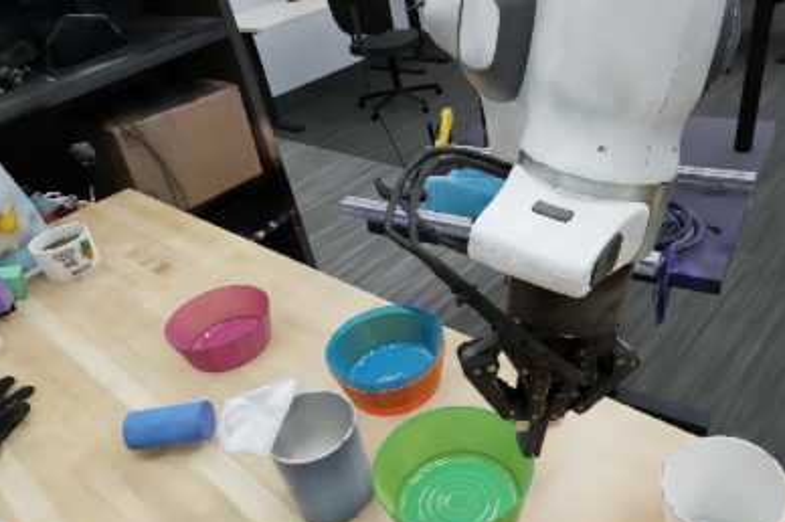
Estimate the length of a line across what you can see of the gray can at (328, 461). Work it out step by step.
Real size ≈ 13.9 cm
Edges: (251, 391), (372, 502)
Size in the image = √((372 − 251)² + (502 − 391)²) = 164 px
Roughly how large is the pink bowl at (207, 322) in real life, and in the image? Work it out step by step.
Real size ≈ 12.4 cm
Edges: (163, 328), (271, 328)
Size in the image = 271 − 163 = 108 px
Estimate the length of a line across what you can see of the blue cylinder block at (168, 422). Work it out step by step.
Real size ≈ 3.7 cm
Edges: (166, 406), (171, 444)
Size in the image = √((171 − 166)² + (444 − 406)²) = 38 px
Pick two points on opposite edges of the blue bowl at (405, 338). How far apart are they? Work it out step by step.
Real size ≈ 11.9 cm
Edges: (325, 349), (442, 349)
Size in the image = 442 − 325 = 117 px
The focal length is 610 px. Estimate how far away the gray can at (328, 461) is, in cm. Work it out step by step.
Depth = focal length × real size / size in the image = 610 × 13.9 / 164 = 51.7 cm
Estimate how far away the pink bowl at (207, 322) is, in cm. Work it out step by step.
Depth = focal length × real size / size in the image = 610 × 12.4 / 108 = 70.0 cm
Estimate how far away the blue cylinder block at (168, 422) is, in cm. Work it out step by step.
Depth = focal length × real size / size in the image = 610 × 3.7 / 38 = 59.4 cm
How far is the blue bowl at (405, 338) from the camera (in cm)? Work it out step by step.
Depth = focal length × real size / size in the image = 610 × 11.9 / 117 = 62.0 cm
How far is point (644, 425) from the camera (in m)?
0.55
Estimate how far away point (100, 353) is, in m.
0.75
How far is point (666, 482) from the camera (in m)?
0.42
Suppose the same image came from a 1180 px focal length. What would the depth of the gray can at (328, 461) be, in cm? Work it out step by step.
Depth = focal length × real size / size in the image = 1180 × 13.9 / 164 = 100.0 cm
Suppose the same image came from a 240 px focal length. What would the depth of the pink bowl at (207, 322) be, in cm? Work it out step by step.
Depth = focal length × real size / size in the image = 240 × 12.4 / 108 = 27.6 cm
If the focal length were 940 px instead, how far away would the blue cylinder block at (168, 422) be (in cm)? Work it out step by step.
Depth = focal length × real size / size in the image = 940 × 3.7 / 38 = 91.5 cm
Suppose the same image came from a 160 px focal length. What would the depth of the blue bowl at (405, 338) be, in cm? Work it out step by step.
Depth = focal length × real size / size in the image = 160 × 11.9 / 117 = 16.3 cm
